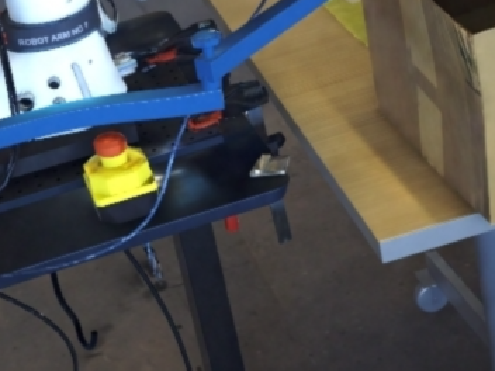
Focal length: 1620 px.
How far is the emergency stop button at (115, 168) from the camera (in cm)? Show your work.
Physical span ≈ 11.0 cm
Edge pixels: (103, 133), (133, 219)
Apparent span = √((133 − 103)² + (219 − 133)²) = 91 px
Distance = focal length × physical span / apparent span = 1620 × 11.0 / 91 = 195.8 cm
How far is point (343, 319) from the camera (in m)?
3.02
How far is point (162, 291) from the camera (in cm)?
322.3
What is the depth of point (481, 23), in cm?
214.0
